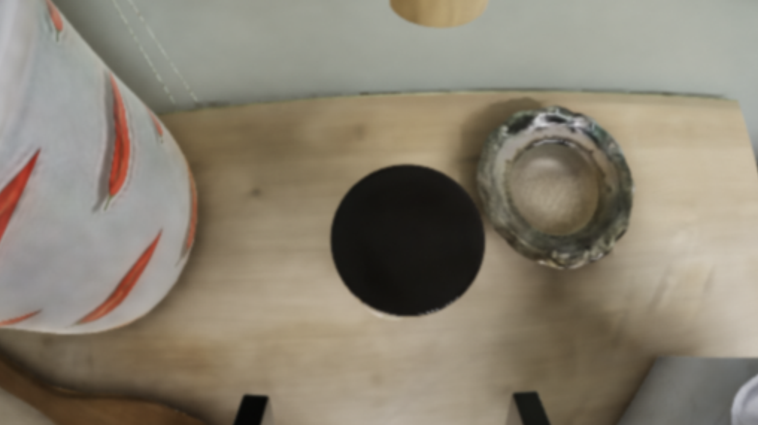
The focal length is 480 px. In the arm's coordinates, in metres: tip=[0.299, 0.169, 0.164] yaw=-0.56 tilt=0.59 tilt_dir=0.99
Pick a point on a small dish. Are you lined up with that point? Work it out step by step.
Small dish: pixel (572, 169)
Going straight down, the gripper lands at: (383, 373)
Offset right in the image ≈ 0.111 m
Offset up in the image ≈ 0.112 m
Image right, in the arm's axes = (cos(yaw), sin(yaw)) = (cos(-0.56), sin(-0.56)) = (0.847, -0.531)
Image up, in the arm's axes = (-sin(yaw), cos(yaw)) = (0.531, 0.847)
Move = offset right × image right + offset up × image up = 0.111 × (0.847, -0.531) + 0.112 × (0.531, 0.847) = (0.153, 0.036) m
Goal = tip + move = (0.299, 0.169) + (0.153, 0.036) = (0.452, 0.205) m
Distance to move = √(0.153² + 0.036²) = 0.157 m
Lined up (within 0.02 m)? 0.157 ≥ 0.02, so no
